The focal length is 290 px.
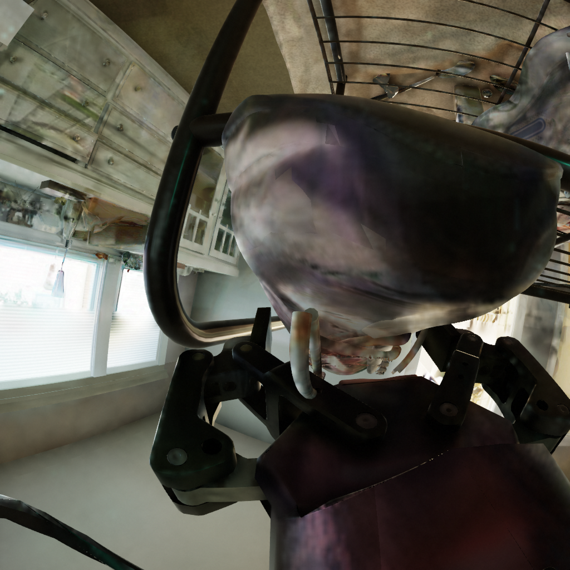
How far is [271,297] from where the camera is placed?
113 mm

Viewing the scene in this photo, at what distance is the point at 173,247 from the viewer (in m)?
0.106

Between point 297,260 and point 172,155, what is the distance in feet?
0.270

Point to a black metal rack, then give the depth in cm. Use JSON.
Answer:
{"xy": [219, 67], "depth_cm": 10.4}

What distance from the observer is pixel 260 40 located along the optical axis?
1038 millimetres

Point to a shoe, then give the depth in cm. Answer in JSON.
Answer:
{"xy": [327, 196], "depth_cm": 4.0}

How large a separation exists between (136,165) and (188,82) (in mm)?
644

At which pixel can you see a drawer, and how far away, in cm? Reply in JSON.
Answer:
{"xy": [145, 144], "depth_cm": 136.7}

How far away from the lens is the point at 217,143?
105 mm

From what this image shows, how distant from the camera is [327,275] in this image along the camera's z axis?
0.051m

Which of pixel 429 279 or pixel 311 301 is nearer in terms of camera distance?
pixel 429 279

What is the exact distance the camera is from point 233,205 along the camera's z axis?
7.2cm

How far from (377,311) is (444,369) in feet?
0.304

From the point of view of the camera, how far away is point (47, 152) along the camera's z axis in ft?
2.838

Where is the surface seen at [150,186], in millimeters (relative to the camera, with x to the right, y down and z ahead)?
(-763, -555, 1460)

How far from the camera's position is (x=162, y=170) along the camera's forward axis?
1.551m

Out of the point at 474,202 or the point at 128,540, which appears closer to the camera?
the point at 474,202

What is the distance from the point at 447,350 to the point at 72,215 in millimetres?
1603

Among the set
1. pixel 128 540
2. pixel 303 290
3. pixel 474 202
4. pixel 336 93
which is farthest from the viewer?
pixel 128 540

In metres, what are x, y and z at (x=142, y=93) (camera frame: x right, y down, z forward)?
(-0.784, -1.057, 1.227)
